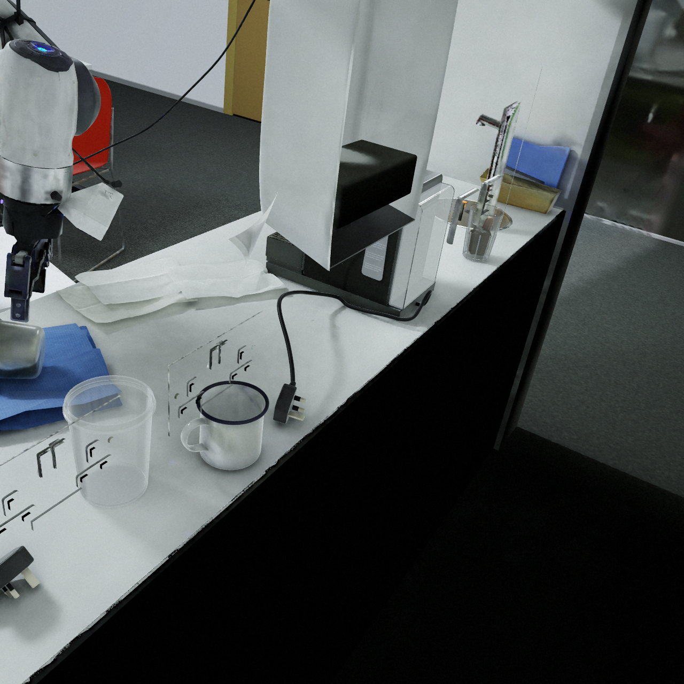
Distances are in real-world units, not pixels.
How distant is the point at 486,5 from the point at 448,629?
1.69 m

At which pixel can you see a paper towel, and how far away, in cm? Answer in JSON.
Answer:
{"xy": [121, 285], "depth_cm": 127.3}

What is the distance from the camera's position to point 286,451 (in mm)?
948

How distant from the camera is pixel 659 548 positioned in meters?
2.15

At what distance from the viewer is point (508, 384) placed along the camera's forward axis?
7.405ft

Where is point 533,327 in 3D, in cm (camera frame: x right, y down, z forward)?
(61.2, -4.5, 222.1)

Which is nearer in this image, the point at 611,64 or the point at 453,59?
the point at 611,64

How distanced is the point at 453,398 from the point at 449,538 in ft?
2.03

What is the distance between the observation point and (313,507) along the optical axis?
1091 millimetres

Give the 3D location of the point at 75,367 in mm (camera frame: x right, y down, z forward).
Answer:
(-396, 39, 1031)

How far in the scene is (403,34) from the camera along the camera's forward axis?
0.95 meters

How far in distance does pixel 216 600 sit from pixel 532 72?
1.65 meters

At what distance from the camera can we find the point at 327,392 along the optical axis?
1080mm

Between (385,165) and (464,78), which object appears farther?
(464,78)

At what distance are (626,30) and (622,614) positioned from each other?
155.5cm

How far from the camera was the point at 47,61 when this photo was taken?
797mm

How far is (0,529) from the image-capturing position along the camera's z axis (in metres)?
0.77

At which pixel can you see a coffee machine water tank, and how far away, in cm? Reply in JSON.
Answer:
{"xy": [435, 207], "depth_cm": 125.3}

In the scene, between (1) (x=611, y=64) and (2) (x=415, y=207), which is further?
(1) (x=611, y=64)
